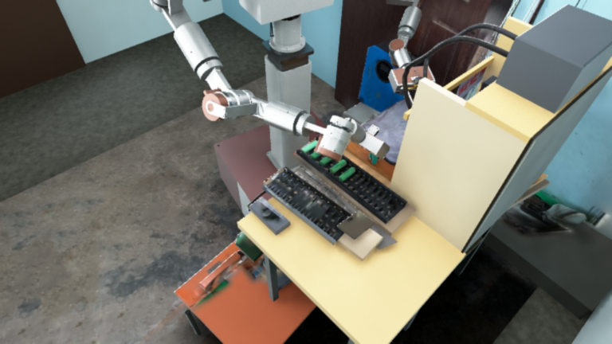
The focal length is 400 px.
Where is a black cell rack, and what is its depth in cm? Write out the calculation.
Location: (366, 186)
Endpoints: (342, 197), (364, 170)
Size in pixels = sqrt((364 - 342)^2 + (197 - 170)^2) = 35 px
Real size ≈ 11.6 cm
Distance from the camera = focal length * real size / size in pixels = 400 * 11.6 / 35 = 132.6 cm
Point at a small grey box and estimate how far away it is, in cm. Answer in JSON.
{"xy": [261, 209], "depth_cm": 122.0}
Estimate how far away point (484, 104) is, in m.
0.877
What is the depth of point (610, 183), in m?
1.705
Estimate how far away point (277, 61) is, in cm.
146.3
